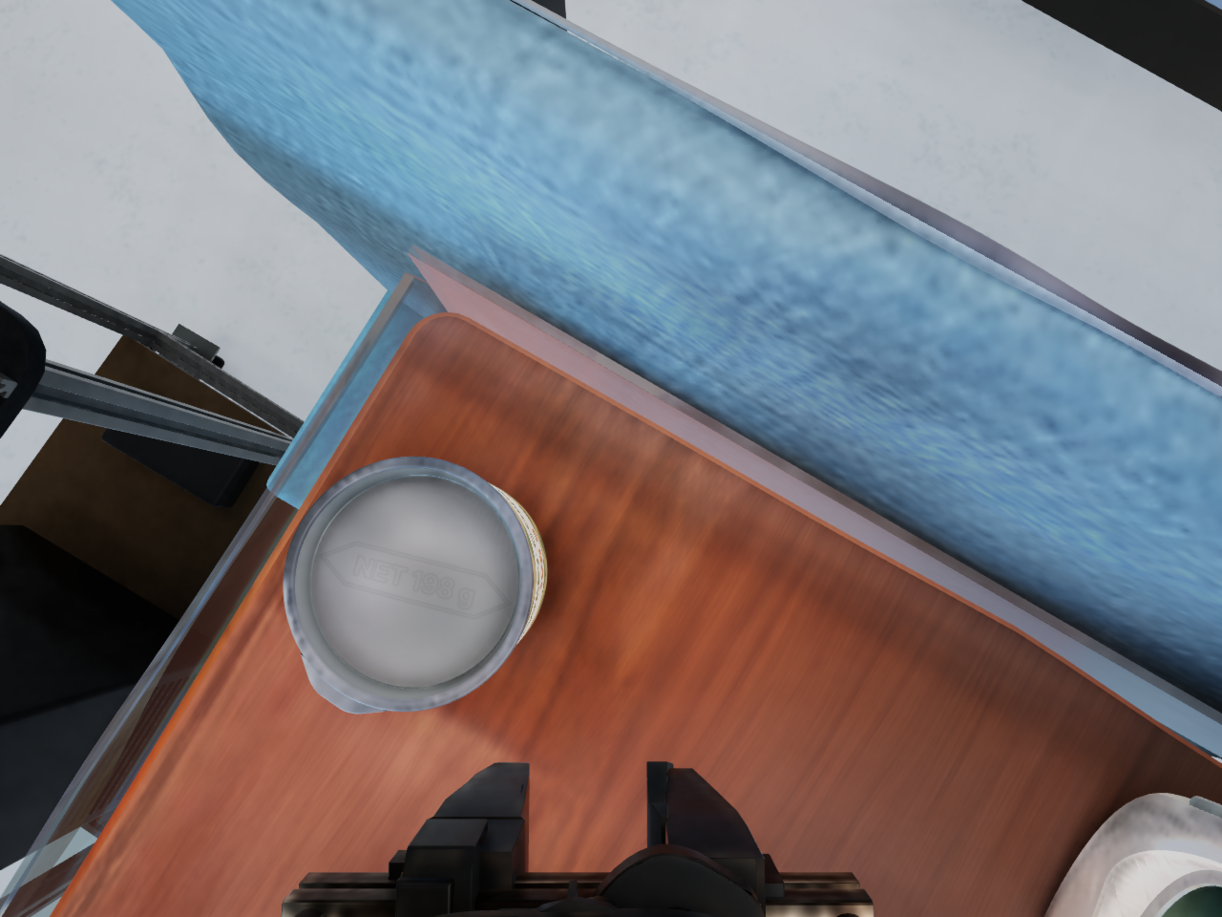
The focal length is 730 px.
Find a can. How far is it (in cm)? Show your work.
Location: (371, 574)
Edge pixels: (289, 623), (542, 539)
Apparent size = √((542 - 289)² + (623 - 539)²) = 267 px
True size ≈ 7.1 cm
Distance from the camera = focal length × true size / apparent size = 730 × 7.1 / 267 = 19.4 cm
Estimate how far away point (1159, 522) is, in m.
0.148
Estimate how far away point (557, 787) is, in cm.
23.8
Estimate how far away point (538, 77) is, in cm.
14.4
